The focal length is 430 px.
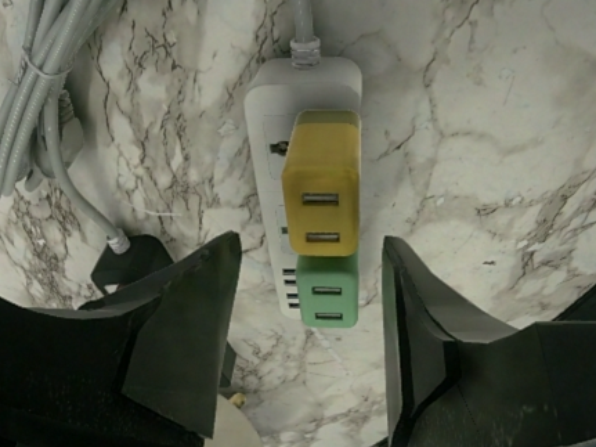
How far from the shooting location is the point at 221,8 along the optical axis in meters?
0.179

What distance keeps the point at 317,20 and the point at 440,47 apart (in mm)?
56

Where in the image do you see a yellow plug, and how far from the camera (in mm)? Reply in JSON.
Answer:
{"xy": [335, 134], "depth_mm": 156}

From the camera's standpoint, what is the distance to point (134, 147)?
0.236m

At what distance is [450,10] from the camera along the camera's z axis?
0.545 ft

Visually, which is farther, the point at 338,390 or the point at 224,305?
the point at 338,390

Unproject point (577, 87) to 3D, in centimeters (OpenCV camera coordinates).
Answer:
(13.6, -7.1, 17.7)

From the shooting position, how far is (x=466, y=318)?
7.7cm

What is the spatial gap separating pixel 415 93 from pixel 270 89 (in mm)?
72

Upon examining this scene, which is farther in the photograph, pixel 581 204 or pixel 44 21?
pixel 581 204

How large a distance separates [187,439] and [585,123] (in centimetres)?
22.8

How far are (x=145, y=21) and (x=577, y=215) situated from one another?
264 millimetres

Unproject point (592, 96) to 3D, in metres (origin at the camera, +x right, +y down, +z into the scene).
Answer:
(0.146, -0.068, 0.177)

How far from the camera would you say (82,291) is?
1.112 feet

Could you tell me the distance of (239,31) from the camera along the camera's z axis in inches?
7.31

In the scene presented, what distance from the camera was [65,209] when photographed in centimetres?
27.5

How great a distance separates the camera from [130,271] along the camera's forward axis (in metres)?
0.261

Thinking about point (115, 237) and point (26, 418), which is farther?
point (115, 237)
